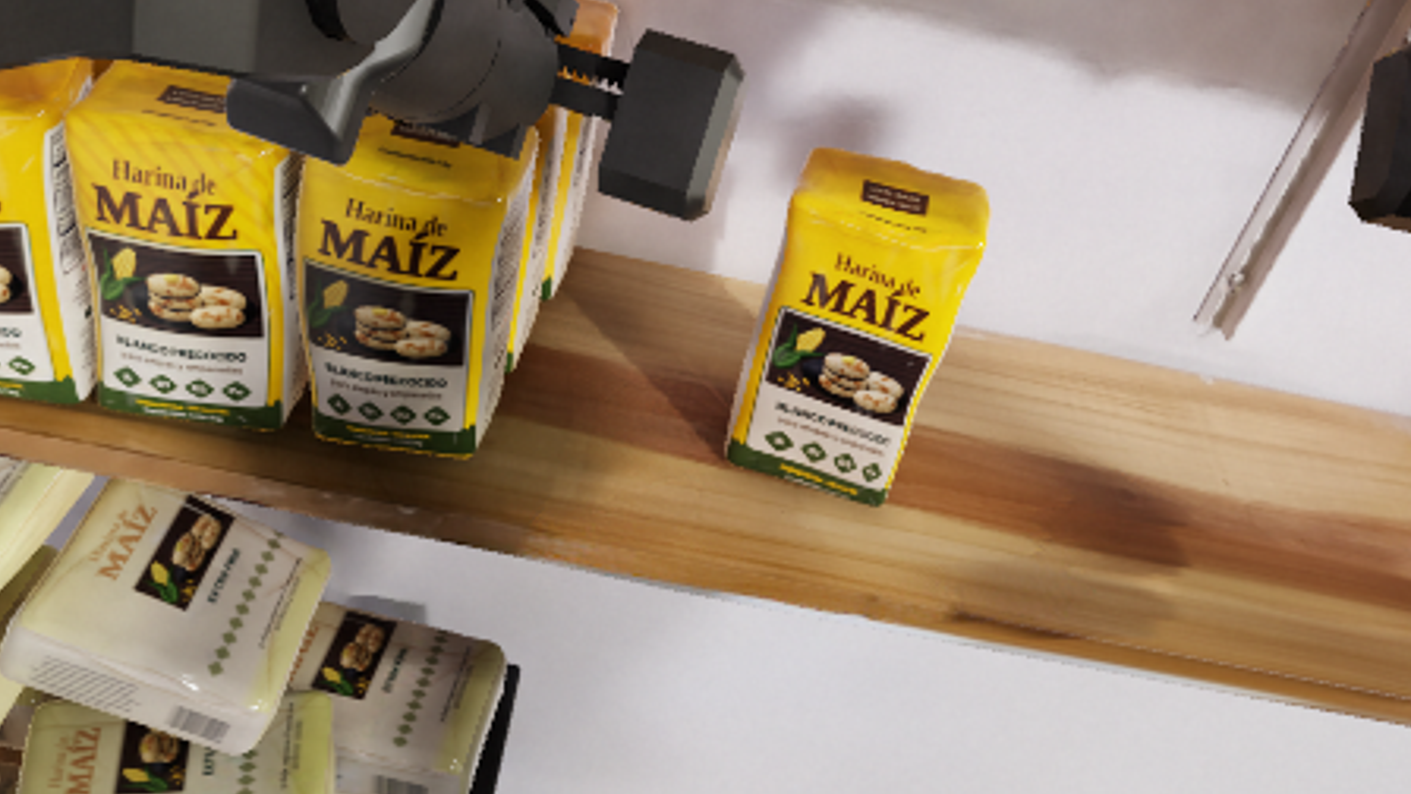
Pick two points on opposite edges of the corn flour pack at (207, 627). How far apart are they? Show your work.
True size ≈ 14.6 cm
Endpoints: (51, 566), (292, 661)
Apparent size = √((292 - 51)² + (661 - 566)²) = 259 px
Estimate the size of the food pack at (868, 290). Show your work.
True size ≈ 20.2 cm
Endpoints: (812, 488), (906, 161)
Apparent size = √((906 - 812)² + (488 - 161)²) = 340 px
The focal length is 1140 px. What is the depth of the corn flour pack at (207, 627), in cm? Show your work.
Distance from the camera = focal length × true size / apparent size = 1140 × 14.6 / 259 = 64.3 cm
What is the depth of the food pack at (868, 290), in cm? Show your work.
Distance from the camera = focal length × true size / apparent size = 1140 × 20.2 / 340 = 67.7 cm
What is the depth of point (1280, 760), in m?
1.127
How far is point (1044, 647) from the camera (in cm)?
64.1
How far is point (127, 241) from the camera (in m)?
0.560
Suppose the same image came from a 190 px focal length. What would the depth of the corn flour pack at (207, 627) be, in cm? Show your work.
Distance from the camera = focal length × true size / apparent size = 190 × 14.6 / 259 = 10.7 cm
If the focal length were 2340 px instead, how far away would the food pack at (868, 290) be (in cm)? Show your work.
Distance from the camera = focal length × true size / apparent size = 2340 × 20.2 / 340 = 139.0 cm
